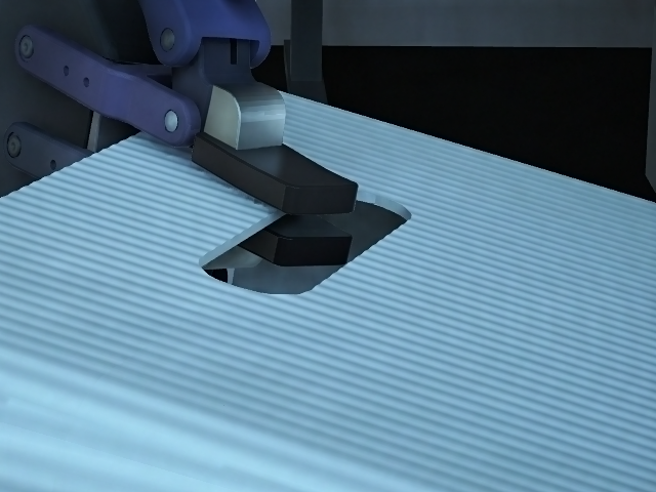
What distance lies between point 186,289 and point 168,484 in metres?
0.08

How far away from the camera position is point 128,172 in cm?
60.9

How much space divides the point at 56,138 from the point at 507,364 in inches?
6.73

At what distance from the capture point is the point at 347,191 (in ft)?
2.00

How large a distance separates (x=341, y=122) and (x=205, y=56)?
8.0 cm

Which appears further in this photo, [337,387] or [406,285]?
[406,285]

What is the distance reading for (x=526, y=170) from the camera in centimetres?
69.2

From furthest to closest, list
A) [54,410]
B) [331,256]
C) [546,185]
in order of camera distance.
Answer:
1. [546,185]
2. [331,256]
3. [54,410]

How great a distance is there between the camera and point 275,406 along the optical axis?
1.582 feet

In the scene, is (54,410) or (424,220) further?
(424,220)

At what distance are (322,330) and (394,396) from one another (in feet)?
0.11

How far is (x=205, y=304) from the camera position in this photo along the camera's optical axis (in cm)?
52.9

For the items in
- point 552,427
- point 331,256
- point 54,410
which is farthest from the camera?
point 331,256

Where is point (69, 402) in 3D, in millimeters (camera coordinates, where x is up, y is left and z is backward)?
(-28, 46, -471)

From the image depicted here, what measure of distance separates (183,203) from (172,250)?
0.04m

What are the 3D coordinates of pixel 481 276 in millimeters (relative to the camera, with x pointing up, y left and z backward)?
(-7, -34, -591)

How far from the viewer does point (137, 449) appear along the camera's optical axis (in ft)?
1.53

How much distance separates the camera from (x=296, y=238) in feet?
1.98

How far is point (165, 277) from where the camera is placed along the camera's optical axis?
0.54 m

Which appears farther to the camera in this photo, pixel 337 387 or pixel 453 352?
pixel 453 352

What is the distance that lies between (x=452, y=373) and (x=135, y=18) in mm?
175

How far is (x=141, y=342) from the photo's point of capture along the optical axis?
49.9cm

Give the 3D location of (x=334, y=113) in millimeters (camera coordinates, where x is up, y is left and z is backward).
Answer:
(35, -2, -706)
